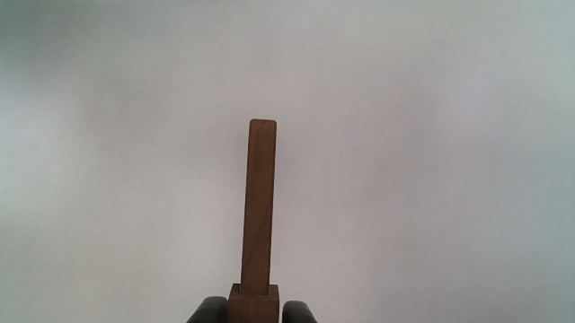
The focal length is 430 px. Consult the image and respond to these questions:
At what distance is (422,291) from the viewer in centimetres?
15.6

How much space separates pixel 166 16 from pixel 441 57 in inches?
4.00

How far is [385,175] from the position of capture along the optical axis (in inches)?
6.19

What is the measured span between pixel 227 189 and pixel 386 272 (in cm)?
6.4

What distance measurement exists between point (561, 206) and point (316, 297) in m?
0.094

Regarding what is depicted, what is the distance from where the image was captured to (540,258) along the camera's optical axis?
156 millimetres

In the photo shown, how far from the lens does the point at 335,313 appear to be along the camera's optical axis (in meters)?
0.156

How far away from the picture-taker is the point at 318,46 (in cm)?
15.9

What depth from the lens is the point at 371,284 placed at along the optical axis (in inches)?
6.14

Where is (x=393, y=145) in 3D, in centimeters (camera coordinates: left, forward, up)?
(-3.8, 15.7, 0.6)

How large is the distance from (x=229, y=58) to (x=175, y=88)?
0.022 meters

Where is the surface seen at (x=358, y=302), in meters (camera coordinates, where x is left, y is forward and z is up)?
(-0.025, 0.156, -0.051)

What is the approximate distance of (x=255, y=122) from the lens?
0.110 meters

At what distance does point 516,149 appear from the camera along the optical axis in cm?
15.8

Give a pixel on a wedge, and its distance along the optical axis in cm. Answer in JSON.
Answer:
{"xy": [243, 301], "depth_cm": 10.0}
